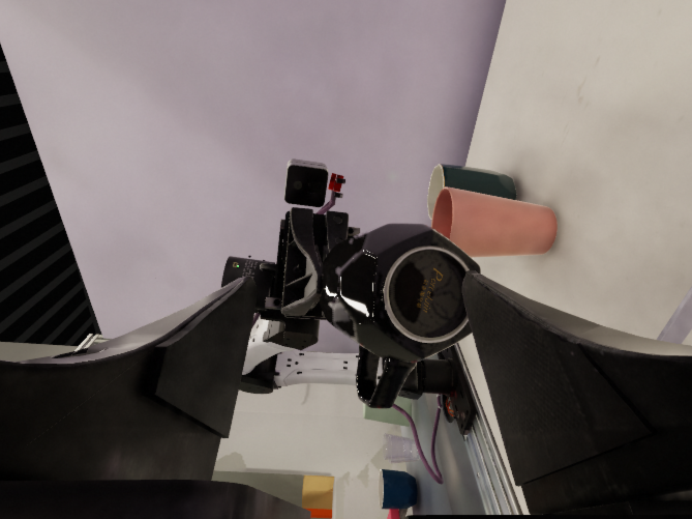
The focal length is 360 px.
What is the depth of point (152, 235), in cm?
89.1
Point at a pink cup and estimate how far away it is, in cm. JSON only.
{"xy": [469, 231], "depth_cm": 40.8}
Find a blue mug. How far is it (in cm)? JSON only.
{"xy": [392, 493], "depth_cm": 87.4}
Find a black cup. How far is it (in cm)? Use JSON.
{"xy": [388, 285], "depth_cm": 16.9}
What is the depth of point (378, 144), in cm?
77.8
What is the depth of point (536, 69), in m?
0.497
